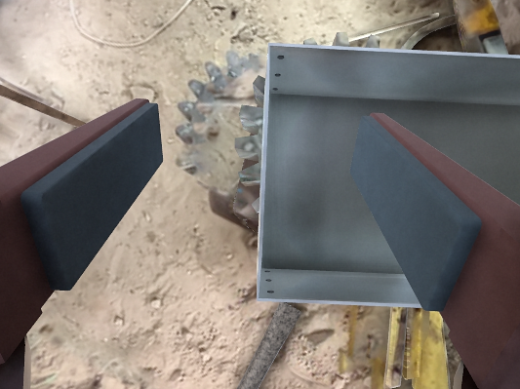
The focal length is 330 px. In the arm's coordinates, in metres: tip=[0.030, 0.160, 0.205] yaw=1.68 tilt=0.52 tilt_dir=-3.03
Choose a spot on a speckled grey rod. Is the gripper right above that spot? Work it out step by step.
Speckled grey rod: pixel (261, 356)
Where the gripper would land: (256, 176)
Offset right in the image ≈ 0.016 m
Offset up in the image ≈ -0.169 m
Image right, in the arm's axes = (cos(yaw), sin(yaw)) = (cos(1.68), sin(1.68)) = (-0.109, 0.994)
Image up, in the arm's axes = (-sin(yaw), cos(yaw)) = (-0.994, -0.109)
Move = offset right × image right + offset up × image up = 0.016 × (-0.109, 0.994) + (-0.169) × (-0.994, -0.109) = (0.166, 0.034) m
Goal = tip + move = (0.030, 0.160) + (0.166, 0.034) = (0.196, 0.194) m
Distance to move = √(0.166² + 0.034²) = 0.169 m
Lined up (within 0.02 m)? 0.169 ≥ 0.02, so no
